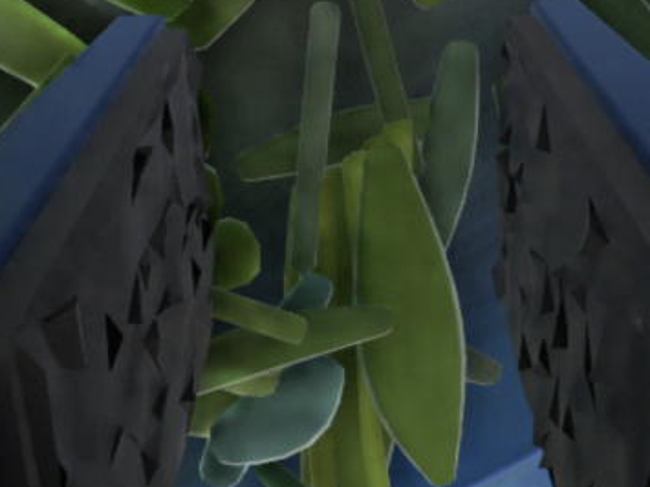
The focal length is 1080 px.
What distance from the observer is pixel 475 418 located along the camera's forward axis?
0.119 m

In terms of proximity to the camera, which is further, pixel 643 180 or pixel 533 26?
pixel 533 26

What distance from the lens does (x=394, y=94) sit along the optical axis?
10.2cm

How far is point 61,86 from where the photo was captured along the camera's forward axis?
0.068 m

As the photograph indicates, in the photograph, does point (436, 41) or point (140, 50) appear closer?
point (140, 50)

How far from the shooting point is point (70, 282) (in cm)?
4.8

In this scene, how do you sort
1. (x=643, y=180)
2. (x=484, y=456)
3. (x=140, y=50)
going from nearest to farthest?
1. (x=643, y=180)
2. (x=140, y=50)
3. (x=484, y=456)

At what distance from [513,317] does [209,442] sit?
0.035 meters

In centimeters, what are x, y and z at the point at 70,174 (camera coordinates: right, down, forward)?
(-1.3, -0.4, 5.6)

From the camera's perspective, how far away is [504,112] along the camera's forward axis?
85mm

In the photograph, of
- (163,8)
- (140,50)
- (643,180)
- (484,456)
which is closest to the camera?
(643,180)

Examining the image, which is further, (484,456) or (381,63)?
(484,456)

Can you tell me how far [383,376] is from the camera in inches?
4.30

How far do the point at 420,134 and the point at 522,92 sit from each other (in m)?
0.030

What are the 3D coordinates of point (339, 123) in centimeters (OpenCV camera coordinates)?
(0.1, -1.2, 10.4)

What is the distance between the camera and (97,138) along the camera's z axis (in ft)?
0.200

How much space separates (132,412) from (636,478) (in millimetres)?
26

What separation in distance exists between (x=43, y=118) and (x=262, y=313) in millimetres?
33

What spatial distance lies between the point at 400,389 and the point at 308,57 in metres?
0.035

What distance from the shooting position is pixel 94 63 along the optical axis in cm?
7.3

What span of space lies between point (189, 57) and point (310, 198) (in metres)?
0.024

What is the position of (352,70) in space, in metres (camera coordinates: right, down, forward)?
(0.003, -0.016, 0.103)

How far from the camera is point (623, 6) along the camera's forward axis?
0.097 meters
